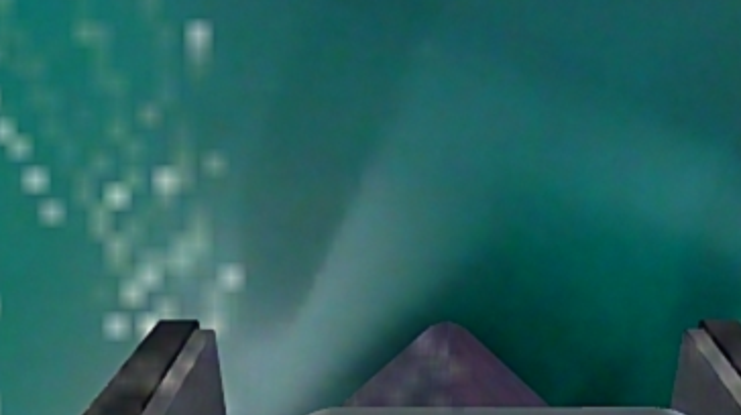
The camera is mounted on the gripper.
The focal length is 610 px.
> Is pixel (536,399) to your left, gripper-wise? Return a boolean.
False
> Left or right of the claw is pixel (520,383)? Reply in plain English.
Relative to the end effector, pixel (520,383) falls on the right.
> What's the distance from my viewpoint to pixel (495,367)? (in millimetres) Reply in plain English.
Pixel (495,367) sits 123 millimeters from the camera.
> Is the gripper currently to the right of pixel (495,367), so that it must move left? Return a boolean.
False
> Along the approach axis only, how far from the fingertips to pixel (520,383)? (in millimetres) Reply in plain English.
The along-axis distance from the fingertips to pixel (520,383) works out to 18 millimeters.
